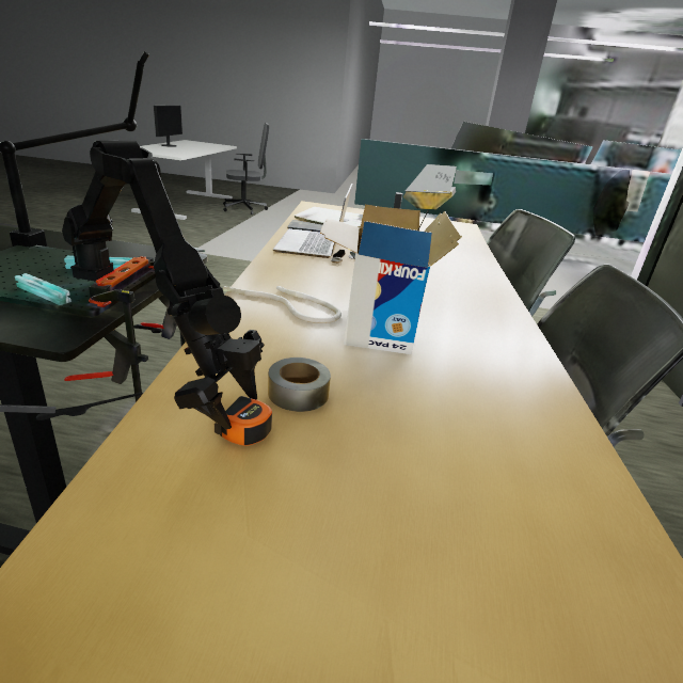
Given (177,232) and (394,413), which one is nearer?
(177,232)

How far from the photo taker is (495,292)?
159.5cm

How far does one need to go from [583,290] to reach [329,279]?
760mm

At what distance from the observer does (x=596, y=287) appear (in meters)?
1.319

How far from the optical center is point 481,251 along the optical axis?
2.034 m

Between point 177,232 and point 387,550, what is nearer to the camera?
point 387,550

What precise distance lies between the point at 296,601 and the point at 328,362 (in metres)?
0.577

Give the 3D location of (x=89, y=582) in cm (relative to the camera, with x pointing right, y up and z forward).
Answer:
(-30.4, -29.0, 57.3)

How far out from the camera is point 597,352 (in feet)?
3.984

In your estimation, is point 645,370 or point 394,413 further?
point 645,370

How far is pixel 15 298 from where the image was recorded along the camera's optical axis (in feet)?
3.306

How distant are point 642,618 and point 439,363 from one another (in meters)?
0.627

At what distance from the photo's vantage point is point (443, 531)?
689 mm

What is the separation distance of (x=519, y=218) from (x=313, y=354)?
4.849ft

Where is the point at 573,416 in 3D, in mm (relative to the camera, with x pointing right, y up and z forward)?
(480, -155, 983)

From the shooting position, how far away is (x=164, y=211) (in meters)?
0.757

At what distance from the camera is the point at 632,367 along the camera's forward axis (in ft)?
3.497
